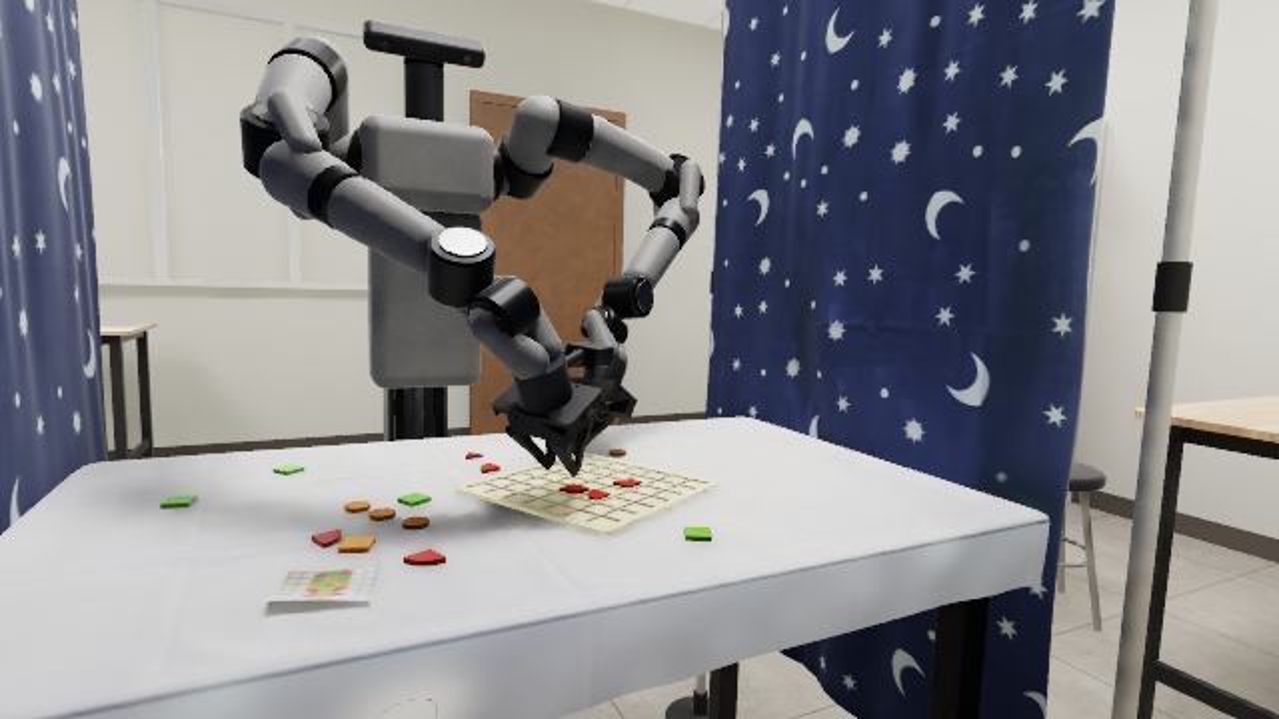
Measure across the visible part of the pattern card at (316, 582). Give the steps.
Physical span ≈ 7.3 cm
Endpoints: (282, 582), (377, 582)
Span in the image = 377 − 282 = 95 px
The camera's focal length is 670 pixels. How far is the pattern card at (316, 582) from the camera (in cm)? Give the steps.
Distance = focal length × physical span ÷ span in the image = 670 × 7.3 ÷ 95 = 51.5 cm
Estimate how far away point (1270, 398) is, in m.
1.72
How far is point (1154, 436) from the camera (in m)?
0.68
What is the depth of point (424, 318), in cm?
105.5
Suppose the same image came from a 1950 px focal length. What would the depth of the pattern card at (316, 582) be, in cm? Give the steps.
Distance = focal length × physical span ÷ span in the image = 1950 × 7.3 ÷ 95 = 149.8 cm
